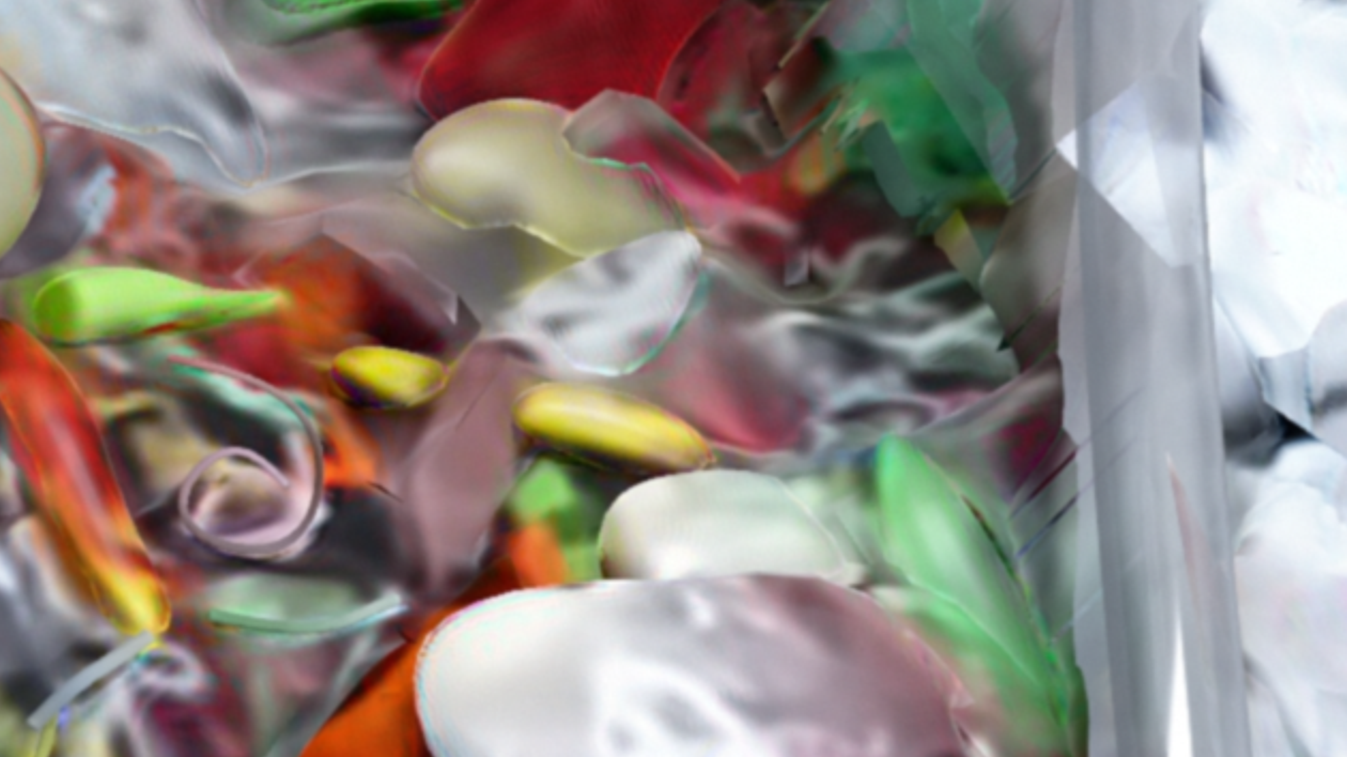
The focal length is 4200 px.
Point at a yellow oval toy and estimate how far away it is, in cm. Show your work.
Location: (405, 379)
Endpoints: (331, 377), (446, 377)
Size in the image = 446 - 331 = 115 px
Real size ≈ 2.1 cm
Depth = focal length * real size / size in the image = 4200 * 2.1 / 115 = 76.7 cm
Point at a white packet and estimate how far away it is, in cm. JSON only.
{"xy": [84, 7], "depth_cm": 79.5}
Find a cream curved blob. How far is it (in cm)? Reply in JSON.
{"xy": [490, 146], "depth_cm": 79.5}
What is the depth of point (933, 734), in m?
0.709
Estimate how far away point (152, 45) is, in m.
0.803
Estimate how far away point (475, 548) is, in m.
0.740
